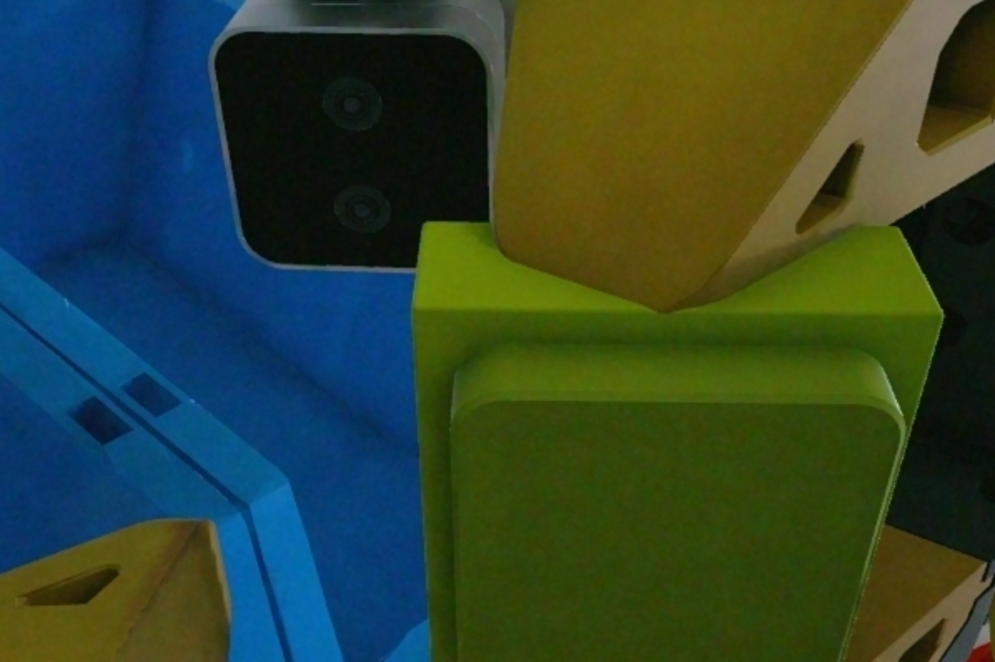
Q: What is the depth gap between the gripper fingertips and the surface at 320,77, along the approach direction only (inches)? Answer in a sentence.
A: Along the tool axis, the surface at 320,77 sits beyond the tool tip by 3.4 in.
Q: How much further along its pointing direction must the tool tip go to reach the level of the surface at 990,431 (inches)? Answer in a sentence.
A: The along-axis distance from the fingertips to the surface at 990,431 works out to 1.9 in.
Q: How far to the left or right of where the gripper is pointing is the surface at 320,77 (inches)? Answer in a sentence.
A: With respect to the gripper tips, the lateral displacement of the surface at 320,77 is 1.4 in left.
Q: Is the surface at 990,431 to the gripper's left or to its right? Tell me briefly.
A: The surface at 990,431 lies to the gripper's right.
